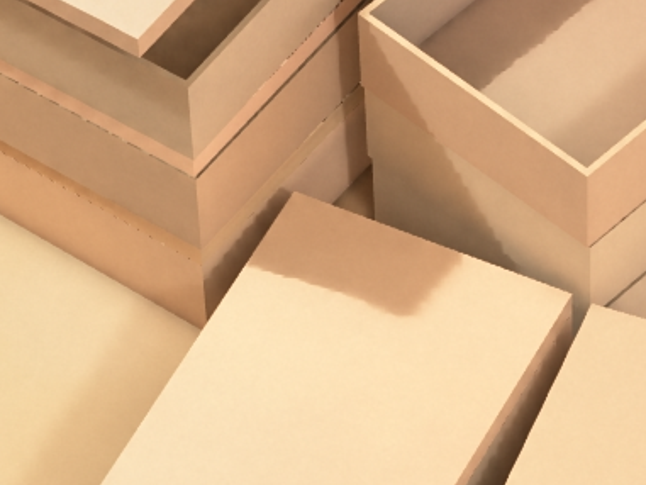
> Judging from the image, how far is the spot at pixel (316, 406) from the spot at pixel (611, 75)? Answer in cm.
35
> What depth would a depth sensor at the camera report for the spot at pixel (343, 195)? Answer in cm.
471
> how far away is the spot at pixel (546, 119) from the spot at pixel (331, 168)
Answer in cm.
22
